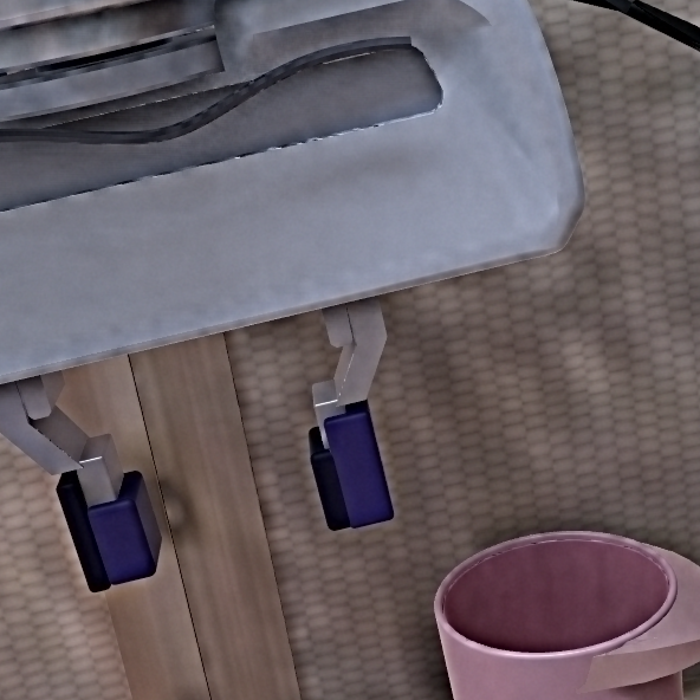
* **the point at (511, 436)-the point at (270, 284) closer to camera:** the point at (270, 284)
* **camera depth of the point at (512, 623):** 424 millimetres
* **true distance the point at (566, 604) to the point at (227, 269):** 197 millimetres
